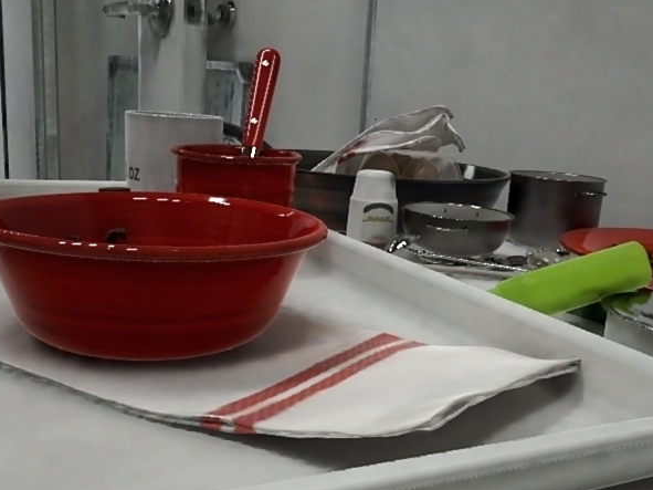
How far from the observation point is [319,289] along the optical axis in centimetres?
51.5

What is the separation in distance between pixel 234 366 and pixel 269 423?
0.074 meters

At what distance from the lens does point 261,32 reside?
1.561 meters

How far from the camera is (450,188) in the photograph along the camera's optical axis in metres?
0.737

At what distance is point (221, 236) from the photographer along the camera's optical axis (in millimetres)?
447

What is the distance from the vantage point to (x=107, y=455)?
0.266 meters

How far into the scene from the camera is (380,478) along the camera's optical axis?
0.202 m

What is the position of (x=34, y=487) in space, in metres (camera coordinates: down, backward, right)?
(0.074, -0.243, -0.089)

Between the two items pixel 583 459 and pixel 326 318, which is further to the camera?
pixel 326 318

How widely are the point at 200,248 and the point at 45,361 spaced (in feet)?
0.296

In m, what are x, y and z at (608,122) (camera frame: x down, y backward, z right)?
(-0.154, -0.990, 0.355)

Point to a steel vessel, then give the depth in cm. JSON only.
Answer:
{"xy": [440, 237], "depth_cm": 62.3}

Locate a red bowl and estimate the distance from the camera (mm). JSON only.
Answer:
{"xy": [252, 249], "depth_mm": 320}

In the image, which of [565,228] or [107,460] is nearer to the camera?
[107,460]

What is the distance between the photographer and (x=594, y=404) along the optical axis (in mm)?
328

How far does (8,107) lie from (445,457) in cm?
222.8

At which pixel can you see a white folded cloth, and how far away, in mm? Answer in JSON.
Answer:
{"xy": [297, 382], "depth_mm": 325}

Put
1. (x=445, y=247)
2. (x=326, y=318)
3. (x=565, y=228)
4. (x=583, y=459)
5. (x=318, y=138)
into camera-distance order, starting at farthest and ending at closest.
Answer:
(x=318, y=138), (x=565, y=228), (x=445, y=247), (x=326, y=318), (x=583, y=459)

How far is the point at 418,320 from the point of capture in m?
0.450

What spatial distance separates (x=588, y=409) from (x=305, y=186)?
17.63 inches
